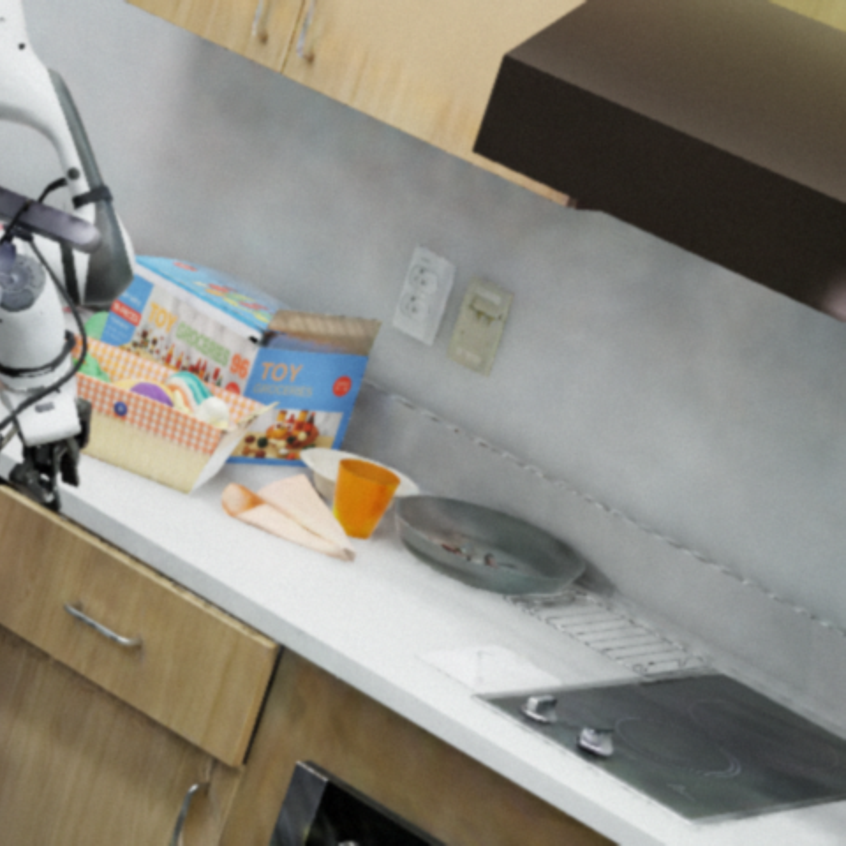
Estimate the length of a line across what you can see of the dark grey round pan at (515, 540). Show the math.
Physical span ≈ 24.1 cm
Opposite edges: (395, 518), (574, 578)
Apparent span = √((574 − 395)² + (578 − 518)²) = 189 px
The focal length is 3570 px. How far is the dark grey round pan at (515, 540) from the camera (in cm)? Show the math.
Distance from the camera = focal length × physical span ÷ apparent span = 3570 × 24.1 ÷ 189 = 455.2 cm
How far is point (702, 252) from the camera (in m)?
3.677
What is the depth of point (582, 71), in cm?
379.3
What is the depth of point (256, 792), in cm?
403.7
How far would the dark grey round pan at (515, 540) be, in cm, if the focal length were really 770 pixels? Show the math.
Distance from the camera = focal length × physical span ÷ apparent span = 770 × 24.1 ÷ 189 = 98.2 cm
